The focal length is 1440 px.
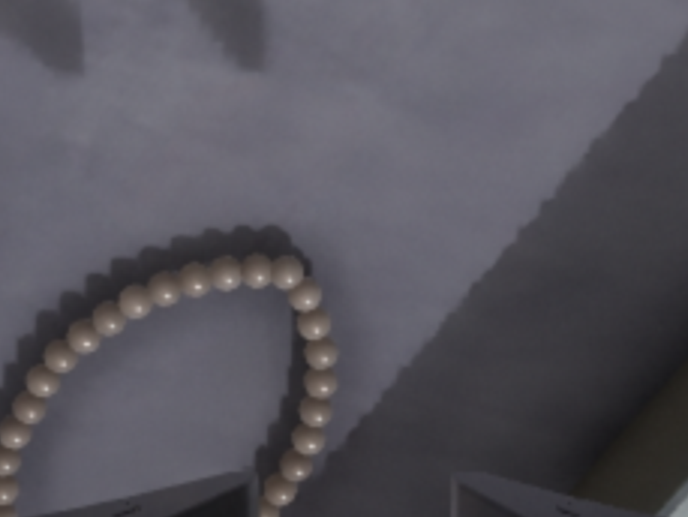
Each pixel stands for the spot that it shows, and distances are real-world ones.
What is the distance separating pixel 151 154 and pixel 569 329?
0.077 metres

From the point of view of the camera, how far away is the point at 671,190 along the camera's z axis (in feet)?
0.789

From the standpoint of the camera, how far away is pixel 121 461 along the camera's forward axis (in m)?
0.256

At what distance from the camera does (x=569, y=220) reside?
0.795 ft

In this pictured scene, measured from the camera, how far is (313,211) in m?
0.243

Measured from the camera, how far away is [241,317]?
0.814 feet

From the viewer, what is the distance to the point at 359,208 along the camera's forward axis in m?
0.242

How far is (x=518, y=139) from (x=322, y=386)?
53 mm

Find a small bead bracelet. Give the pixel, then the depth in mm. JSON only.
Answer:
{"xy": [1, 458], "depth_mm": 249}

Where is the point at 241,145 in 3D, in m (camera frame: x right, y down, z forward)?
(-0.017, -0.019, 0.240)

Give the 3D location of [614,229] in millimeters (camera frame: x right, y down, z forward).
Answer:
(46, -5, 243)

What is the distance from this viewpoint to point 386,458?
0.255 metres

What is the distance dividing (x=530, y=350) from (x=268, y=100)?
0.062 m

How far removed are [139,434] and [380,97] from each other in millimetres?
73

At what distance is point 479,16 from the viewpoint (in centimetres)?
23.3
